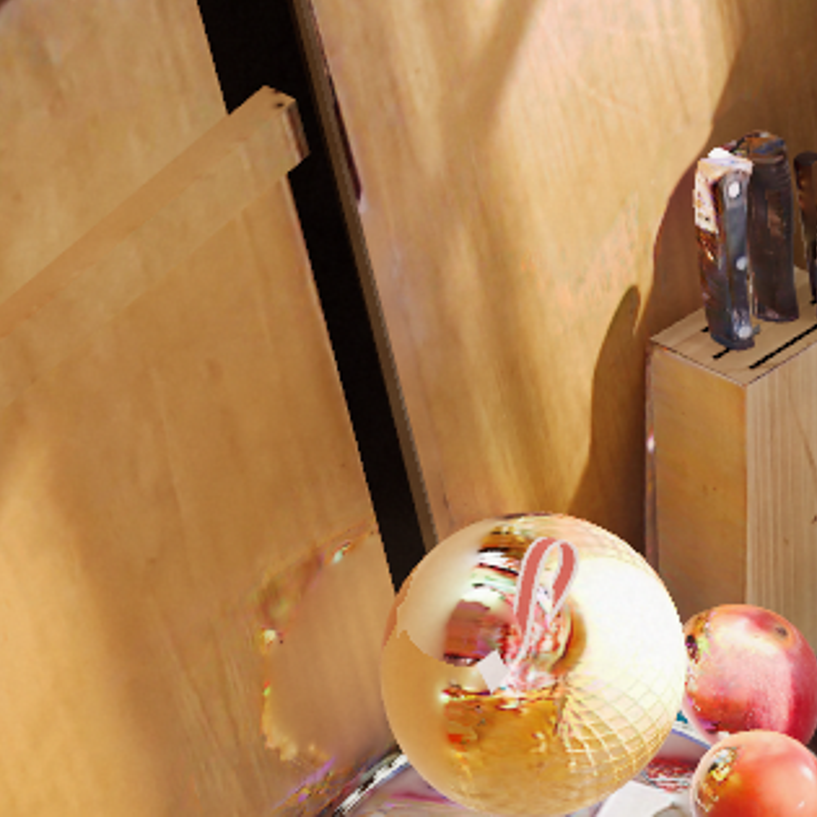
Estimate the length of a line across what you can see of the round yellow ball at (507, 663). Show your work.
Actual size ≈ 15.1 cm
Endpoints: (379, 663), (684, 663)
Size in pixels = 684 − 379 = 305 px
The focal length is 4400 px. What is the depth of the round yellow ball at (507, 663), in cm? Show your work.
Depth = focal length × actual size / size in pixels = 4400 × 15.1 / 305 = 217.8 cm
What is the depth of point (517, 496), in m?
2.271
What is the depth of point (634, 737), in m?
2.155
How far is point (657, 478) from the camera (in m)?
2.347
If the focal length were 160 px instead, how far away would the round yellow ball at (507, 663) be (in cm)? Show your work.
Depth = focal length × actual size / size in pixels = 160 × 15.1 / 305 = 7.9 cm
